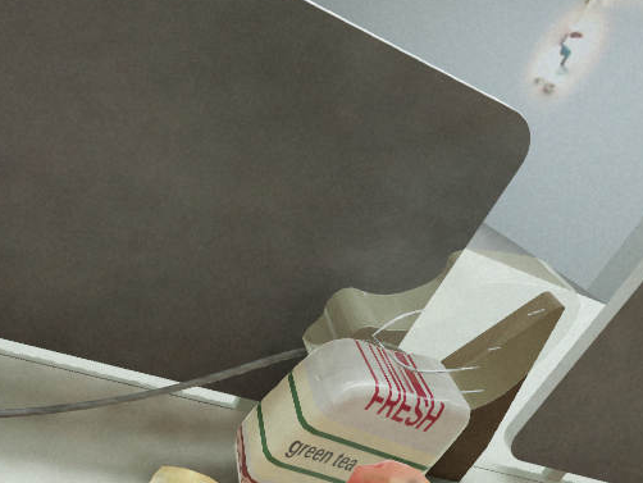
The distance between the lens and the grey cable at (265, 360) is 20.6 inches.
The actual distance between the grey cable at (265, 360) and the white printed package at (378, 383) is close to 4.1 inches.
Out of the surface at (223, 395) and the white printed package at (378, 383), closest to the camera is the white printed package at (378, 383).
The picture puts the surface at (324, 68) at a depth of 18.2 inches.
